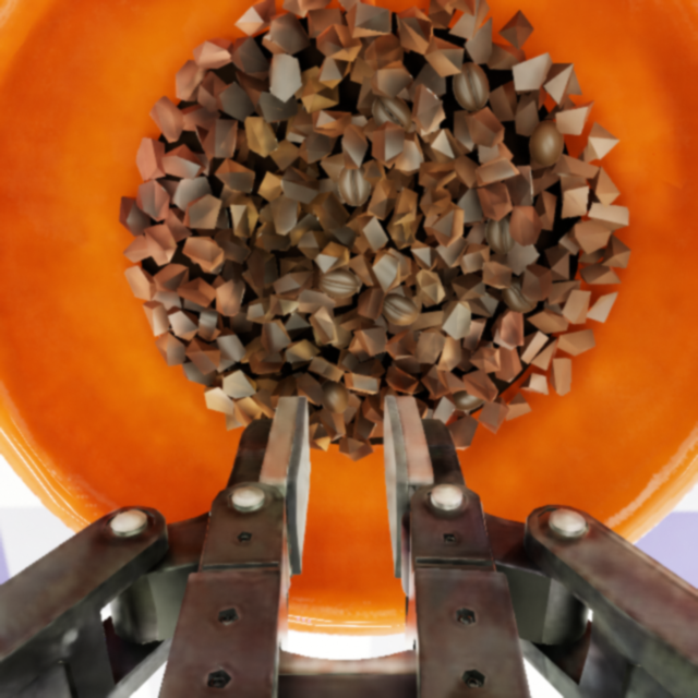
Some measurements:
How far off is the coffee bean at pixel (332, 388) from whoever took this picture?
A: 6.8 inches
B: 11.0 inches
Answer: A
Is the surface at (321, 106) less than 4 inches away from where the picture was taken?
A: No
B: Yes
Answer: A
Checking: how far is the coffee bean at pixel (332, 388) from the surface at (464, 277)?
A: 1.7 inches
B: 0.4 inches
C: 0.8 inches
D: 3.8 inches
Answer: A
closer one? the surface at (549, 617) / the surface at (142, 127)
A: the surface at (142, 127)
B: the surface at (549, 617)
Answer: B
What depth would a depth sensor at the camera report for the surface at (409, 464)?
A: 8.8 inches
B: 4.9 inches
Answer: B
